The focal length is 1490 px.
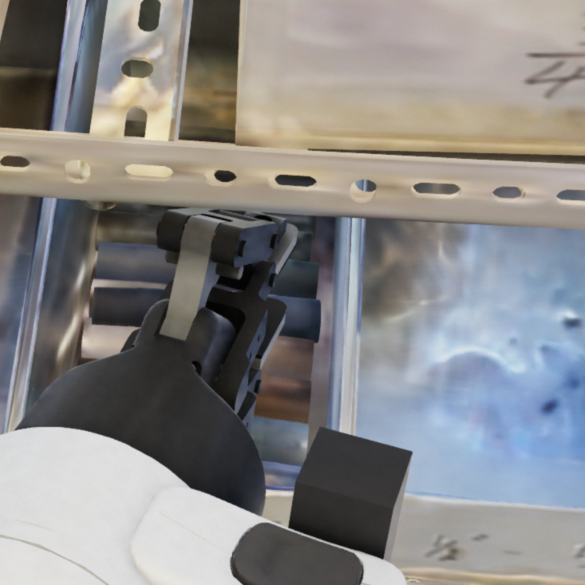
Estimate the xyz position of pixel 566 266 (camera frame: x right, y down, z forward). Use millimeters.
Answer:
(128, -12, 707)

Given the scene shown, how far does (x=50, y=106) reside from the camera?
75.3 centimetres

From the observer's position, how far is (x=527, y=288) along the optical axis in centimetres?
69.5

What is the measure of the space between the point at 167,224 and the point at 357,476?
104 mm

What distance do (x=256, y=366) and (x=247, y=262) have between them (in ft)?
0.267

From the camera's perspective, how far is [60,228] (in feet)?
1.973

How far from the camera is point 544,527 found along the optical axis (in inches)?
21.70

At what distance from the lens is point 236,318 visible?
48.2cm

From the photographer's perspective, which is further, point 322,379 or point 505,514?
point 322,379

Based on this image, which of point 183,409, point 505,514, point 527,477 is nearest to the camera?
point 183,409

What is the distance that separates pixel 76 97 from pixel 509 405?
0.744 feet

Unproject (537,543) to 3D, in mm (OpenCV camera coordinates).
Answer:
(90, 93, 561)

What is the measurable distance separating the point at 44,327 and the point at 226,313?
12.2cm

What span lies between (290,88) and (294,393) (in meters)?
0.273

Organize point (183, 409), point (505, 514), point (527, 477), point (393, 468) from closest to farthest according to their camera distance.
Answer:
point (393, 468), point (183, 409), point (505, 514), point (527, 477)

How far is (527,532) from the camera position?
55.4 centimetres

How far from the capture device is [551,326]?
0.681 m

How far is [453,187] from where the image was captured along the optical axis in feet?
2.406

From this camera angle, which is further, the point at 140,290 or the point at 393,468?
the point at 140,290

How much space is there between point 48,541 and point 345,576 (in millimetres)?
73

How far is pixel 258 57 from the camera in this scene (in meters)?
0.362

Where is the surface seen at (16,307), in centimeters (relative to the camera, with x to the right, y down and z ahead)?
(-12.5, 0.7, 67.1)

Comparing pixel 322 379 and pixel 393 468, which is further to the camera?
pixel 322 379
